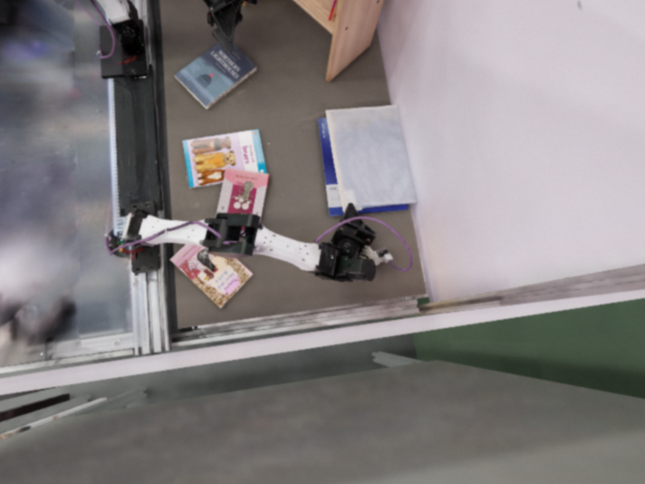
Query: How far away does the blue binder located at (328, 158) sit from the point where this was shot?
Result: About 121.3 centimeters from the camera.
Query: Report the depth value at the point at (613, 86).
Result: 50.9 centimeters.
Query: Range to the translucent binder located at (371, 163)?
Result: I'd estimate 122.5 centimeters.
